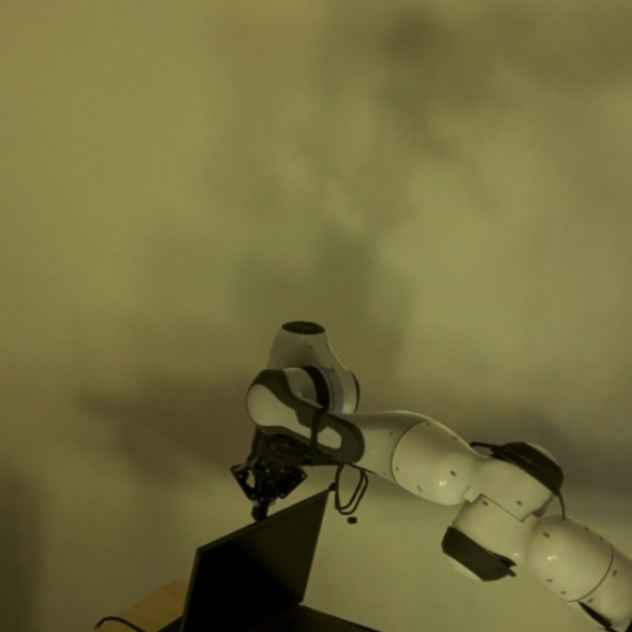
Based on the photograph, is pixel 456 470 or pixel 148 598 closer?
pixel 456 470

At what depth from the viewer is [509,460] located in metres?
4.030

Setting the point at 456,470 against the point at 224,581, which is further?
the point at 224,581

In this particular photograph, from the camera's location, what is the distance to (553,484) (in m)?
4.033

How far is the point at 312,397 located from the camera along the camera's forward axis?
4.234 m

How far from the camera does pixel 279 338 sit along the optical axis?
170.13 inches

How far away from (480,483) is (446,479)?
0.055 meters

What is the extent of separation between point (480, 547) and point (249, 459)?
1.822 ft

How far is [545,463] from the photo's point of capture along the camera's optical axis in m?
4.028

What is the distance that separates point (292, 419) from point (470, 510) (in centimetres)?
33.0

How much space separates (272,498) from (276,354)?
27.0cm

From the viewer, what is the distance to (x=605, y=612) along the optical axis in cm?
402.4

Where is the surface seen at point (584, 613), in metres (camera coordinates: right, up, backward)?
(0.395, -0.437, -4.042)

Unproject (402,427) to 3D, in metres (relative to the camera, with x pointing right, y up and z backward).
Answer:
(0.129, -0.166, -4.083)

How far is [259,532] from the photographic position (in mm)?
4497

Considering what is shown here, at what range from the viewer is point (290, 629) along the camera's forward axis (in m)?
4.630

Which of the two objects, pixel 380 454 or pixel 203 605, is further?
pixel 203 605
